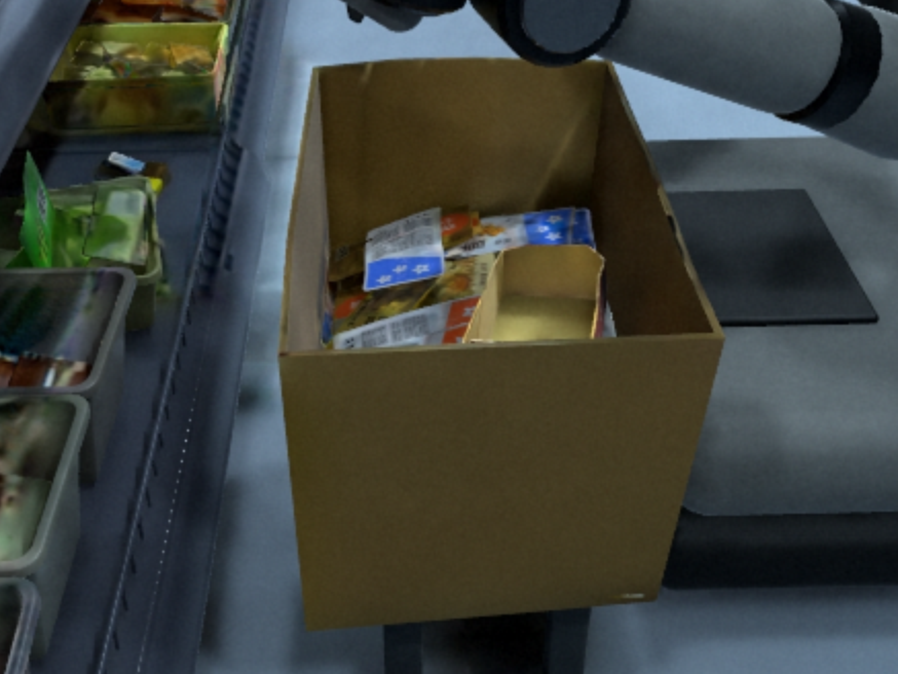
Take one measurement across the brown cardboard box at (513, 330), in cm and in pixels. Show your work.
Actual size ~ 24.4 cm
Opposite edges: (277, 351), (715, 313)
Size in pixels = sqrt((715 - 277)**2 + (351 - 313)**2) = 440 px
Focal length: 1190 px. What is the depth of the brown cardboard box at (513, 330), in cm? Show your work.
Depth = focal length * actual size / size in pixels = 1190 * 24.4 / 440 = 66.0 cm
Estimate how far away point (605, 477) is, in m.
0.69
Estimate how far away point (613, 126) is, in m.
0.90
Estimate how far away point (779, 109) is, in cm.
58.7
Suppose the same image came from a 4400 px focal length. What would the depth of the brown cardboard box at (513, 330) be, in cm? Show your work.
Depth = focal length * actual size / size in pixels = 4400 * 24.4 / 440 = 244.0 cm
